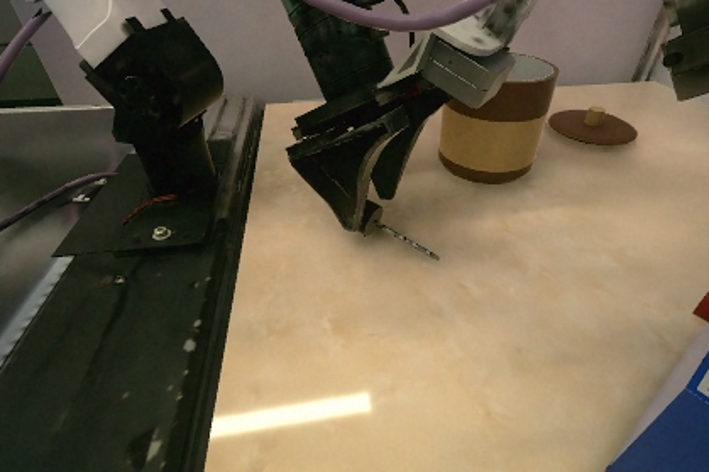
The length of the round lid at <588, 122> is what (centimetres)? Digits only.

11.1

